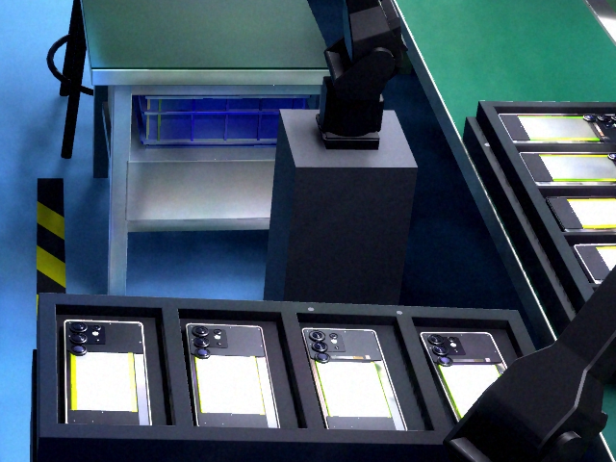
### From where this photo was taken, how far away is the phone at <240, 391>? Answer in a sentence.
From the viewpoint of this photo, the phone at <240, 391> is 1.47 m away.

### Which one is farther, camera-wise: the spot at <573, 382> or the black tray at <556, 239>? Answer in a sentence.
Of the spot at <573, 382> and the black tray at <556, 239>, the one sitting further away is the black tray at <556, 239>.

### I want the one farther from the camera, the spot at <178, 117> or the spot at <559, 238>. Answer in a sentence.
In terms of distance to the camera, between the spot at <178, 117> and the spot at <559, 238> the larger belongs to the spot at <178, 117>.

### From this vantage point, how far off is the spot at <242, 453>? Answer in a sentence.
Relative to the camera, the spot at <242, 453> sits at a depth of 1.40 m.

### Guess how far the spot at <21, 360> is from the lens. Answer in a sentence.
In camera coordinates, the spot at <21, 360> has a depth of 2.58 m.

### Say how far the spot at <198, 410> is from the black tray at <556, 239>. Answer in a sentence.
Going straight from the spot at <198, 410> to the black tray at <556, 239> covers 0.44 m.

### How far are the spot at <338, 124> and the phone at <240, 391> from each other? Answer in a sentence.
The estimated distance from the phone at <240, 391> to the spot at <338, 124> is 0.42 m.

